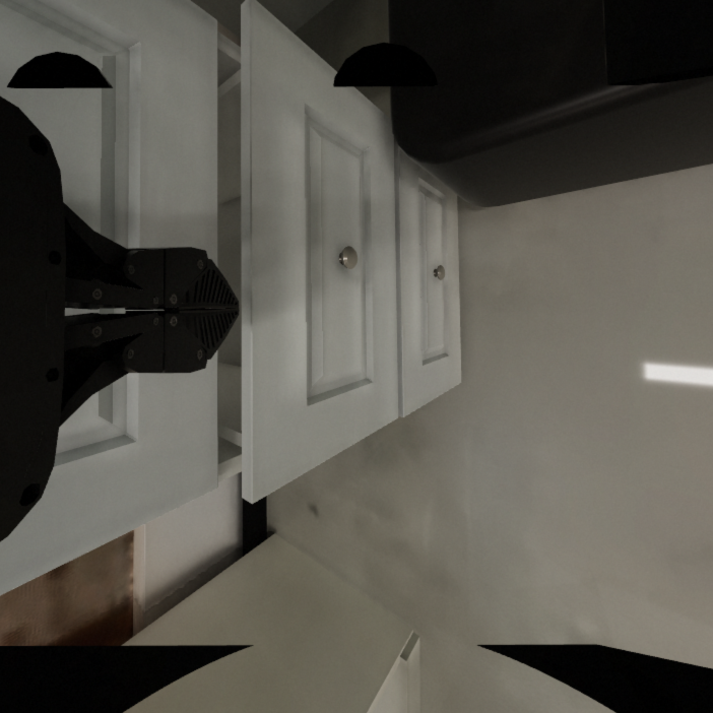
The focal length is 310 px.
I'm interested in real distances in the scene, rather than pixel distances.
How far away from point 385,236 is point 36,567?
386 mm

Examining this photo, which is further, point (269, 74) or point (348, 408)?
point (348, 408)

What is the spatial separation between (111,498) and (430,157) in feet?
1.291

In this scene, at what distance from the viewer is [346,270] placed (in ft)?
1.045

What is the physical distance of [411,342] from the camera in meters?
0.440

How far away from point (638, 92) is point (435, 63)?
0.594 feet

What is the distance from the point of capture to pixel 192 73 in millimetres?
198

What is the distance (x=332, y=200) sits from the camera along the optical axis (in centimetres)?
28.8

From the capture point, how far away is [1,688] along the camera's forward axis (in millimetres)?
13

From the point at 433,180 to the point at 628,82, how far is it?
534 mm

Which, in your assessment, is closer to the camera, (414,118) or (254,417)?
(254,417)

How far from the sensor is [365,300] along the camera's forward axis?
0.360m

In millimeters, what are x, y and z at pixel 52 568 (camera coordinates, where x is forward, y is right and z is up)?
(199, -175, -112)

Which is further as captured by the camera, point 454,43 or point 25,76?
point 454,43

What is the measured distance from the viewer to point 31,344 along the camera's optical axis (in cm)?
5.9

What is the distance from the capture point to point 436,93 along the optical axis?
278 mm

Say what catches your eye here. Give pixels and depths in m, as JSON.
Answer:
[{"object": "white desk drawer", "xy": [431, 351], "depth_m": 0.509}]

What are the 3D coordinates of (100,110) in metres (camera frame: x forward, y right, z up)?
(0.162, -0.166, 0.160)
